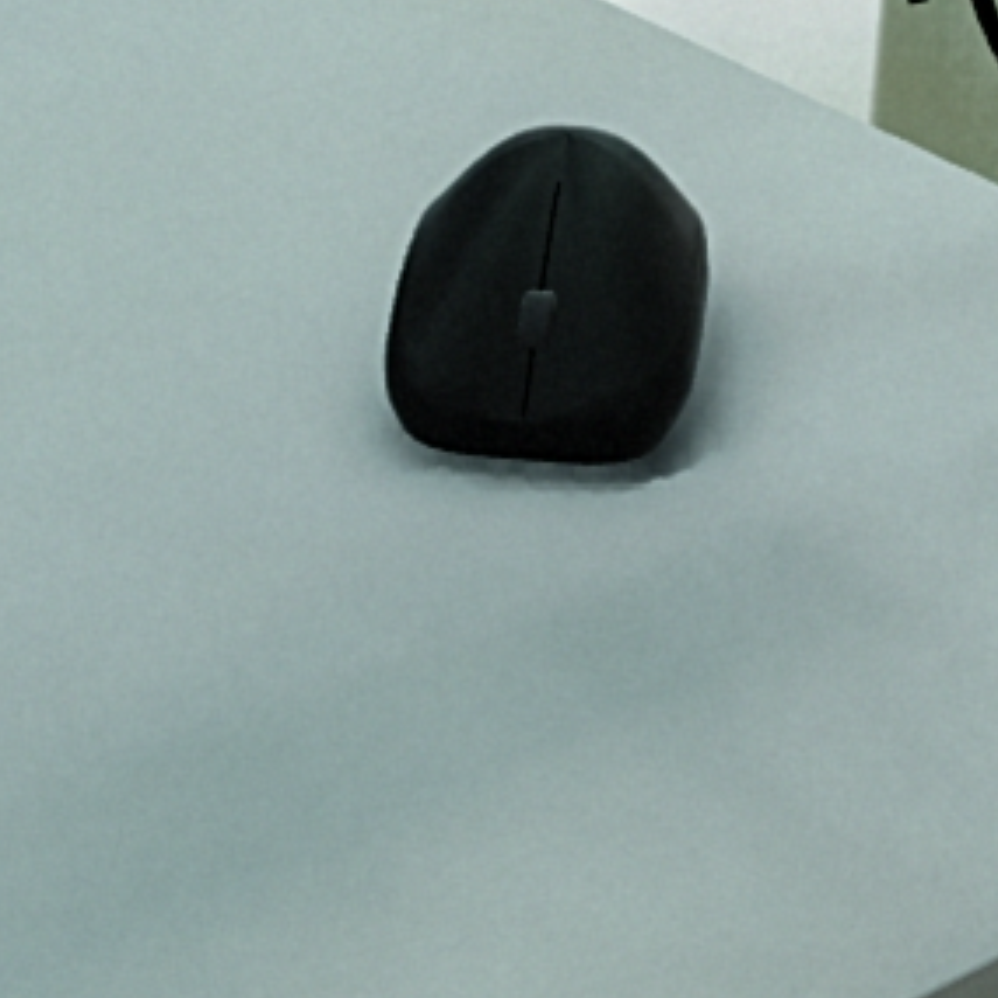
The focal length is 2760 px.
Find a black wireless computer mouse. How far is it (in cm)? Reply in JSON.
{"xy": [527, 337], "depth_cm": 47.7}
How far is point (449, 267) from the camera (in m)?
0.489
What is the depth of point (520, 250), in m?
0.489
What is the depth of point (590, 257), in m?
0.487
